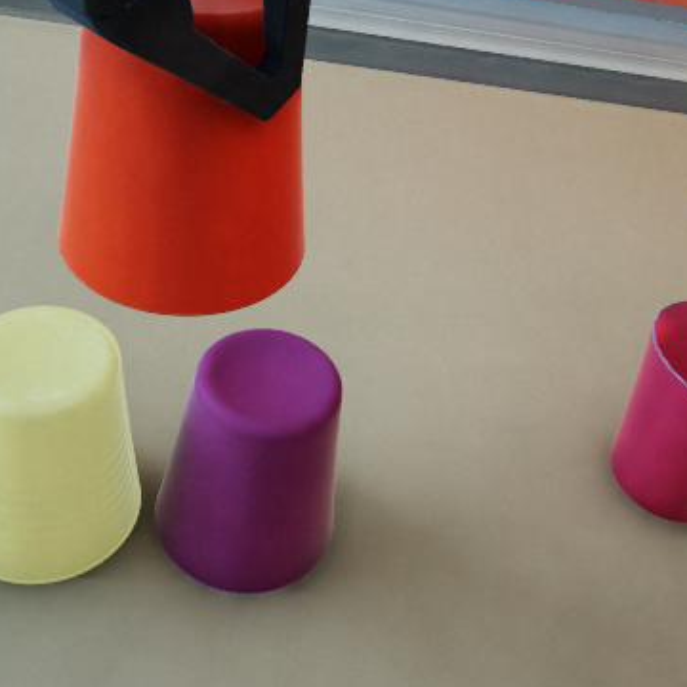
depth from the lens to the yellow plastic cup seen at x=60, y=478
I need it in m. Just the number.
0.319
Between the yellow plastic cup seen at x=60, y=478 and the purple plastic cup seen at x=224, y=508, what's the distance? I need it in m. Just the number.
0.060
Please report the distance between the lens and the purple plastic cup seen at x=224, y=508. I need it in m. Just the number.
0.334
